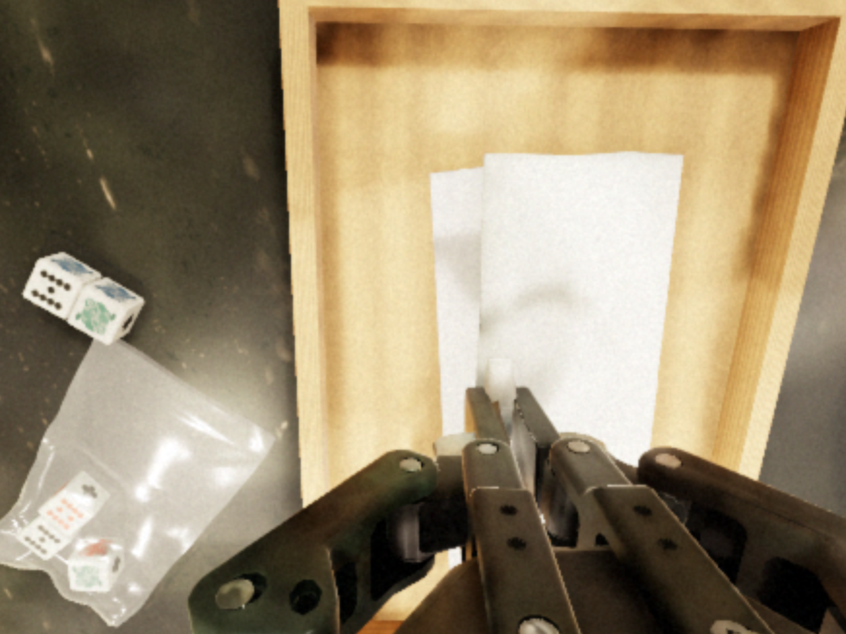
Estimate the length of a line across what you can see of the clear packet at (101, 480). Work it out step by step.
Actual size ≈ 7.2 cm
Endpoints: (39, 446), (199, 534)
Size in the image = √((199 − 39)² + (534 − 446)²) = 183 px
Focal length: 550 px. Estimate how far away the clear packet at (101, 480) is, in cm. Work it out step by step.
Distance = focal length × actual size ÷ size in the image = 550 × 7.2 ÷ 183 = 21.6 cm
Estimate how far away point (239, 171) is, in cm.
19.4
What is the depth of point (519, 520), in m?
0.10
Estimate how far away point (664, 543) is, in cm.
9.1
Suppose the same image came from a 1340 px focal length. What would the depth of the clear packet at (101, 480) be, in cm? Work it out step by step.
Distance = focal length × actual size ÷ size in the image = 1340 × 7.2 ÷ 183 = 52.7 cm
